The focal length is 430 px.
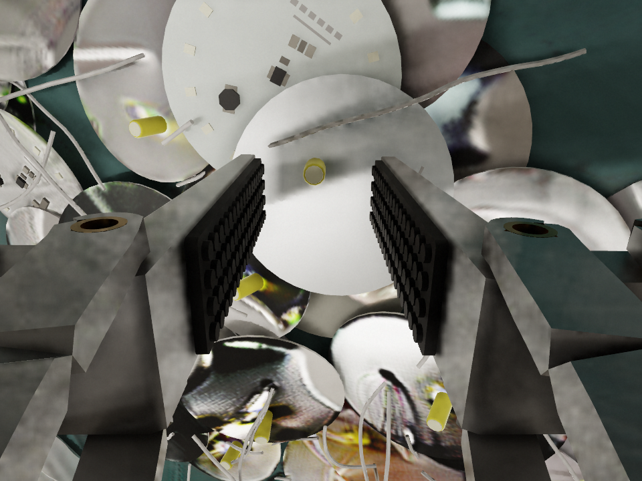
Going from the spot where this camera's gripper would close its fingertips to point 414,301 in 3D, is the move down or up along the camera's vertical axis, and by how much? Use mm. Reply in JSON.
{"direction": "down", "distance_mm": 26}

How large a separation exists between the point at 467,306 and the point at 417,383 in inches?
5.17

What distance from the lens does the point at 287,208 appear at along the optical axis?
5.95 inches

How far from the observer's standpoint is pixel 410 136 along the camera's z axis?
0.468ft

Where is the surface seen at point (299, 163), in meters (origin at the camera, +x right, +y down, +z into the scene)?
(-0.007, -0.026, 0.146)

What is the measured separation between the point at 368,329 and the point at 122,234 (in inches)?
5.44

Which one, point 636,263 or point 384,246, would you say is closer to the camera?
point 636,263

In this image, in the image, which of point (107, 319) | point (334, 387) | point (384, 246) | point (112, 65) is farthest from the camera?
point (334, 387)

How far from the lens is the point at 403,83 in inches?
5.69

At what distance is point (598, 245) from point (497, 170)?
0.042 meters

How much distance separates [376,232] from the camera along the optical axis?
117 millimetres

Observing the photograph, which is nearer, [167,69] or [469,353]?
[469,353]

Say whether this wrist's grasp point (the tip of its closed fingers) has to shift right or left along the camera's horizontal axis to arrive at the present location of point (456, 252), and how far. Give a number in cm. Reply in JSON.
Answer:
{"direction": "right", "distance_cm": 2.0}

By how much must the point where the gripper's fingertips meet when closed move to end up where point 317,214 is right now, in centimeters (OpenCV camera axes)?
(0.0, 0.6, 1.9)

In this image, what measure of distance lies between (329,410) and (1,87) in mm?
215

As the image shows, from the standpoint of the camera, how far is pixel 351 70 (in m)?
0.138

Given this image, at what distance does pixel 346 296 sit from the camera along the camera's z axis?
18.1 centimetres

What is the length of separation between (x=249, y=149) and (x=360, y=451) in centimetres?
12.7

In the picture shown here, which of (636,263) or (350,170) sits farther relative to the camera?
(350,170)

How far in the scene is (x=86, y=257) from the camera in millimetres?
41

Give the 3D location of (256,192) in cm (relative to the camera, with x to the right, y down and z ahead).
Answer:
(-1.7, -1.3, 11.4)

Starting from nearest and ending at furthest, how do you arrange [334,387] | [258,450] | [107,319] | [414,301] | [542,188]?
[107,319], [414,301], [542,188], [334,387], [258,450]

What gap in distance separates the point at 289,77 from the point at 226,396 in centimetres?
14.6

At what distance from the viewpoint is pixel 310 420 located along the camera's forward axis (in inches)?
8.31

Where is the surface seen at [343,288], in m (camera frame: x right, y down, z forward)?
(0.009, 0.018, 0.161)

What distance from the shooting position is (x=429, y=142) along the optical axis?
14.3 cm

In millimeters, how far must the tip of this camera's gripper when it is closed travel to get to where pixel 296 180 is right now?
18
